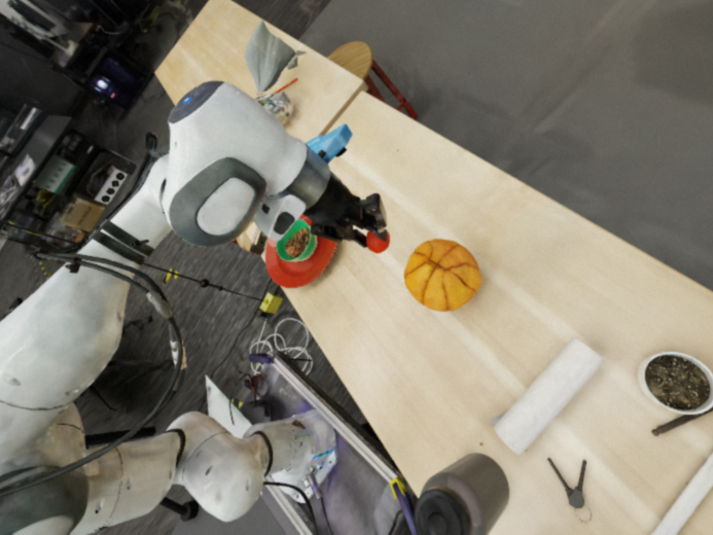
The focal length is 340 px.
Check the length of the white cardboard roll at (569, 365).
Answer: 0.202 meters.
Any idea how far the white cardboard roll at (569, 365) is from the white plant pot at (685, 383)?
Answer: 0.141 meters.
